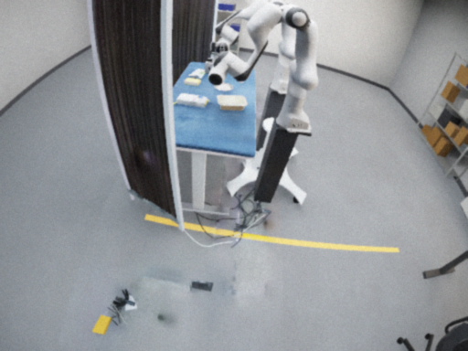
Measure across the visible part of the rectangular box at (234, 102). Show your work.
Actual span ≈ 17.8 cm
Opposite edges: (218, 102), (246, 102)
Span in the image = 246 − 218 = 28 px
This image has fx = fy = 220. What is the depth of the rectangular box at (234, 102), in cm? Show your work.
Distance = focal length × actual span / span in the image = 220 × 17.8 / 28 = 139.9 cm
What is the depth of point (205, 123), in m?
1.216
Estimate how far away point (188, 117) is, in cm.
124.1
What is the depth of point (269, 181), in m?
1.616
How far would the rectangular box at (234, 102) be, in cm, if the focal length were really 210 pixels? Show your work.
Distance = focal length × actual span / span in the image = 210 × 17.8 / 28 = 133.5 cm
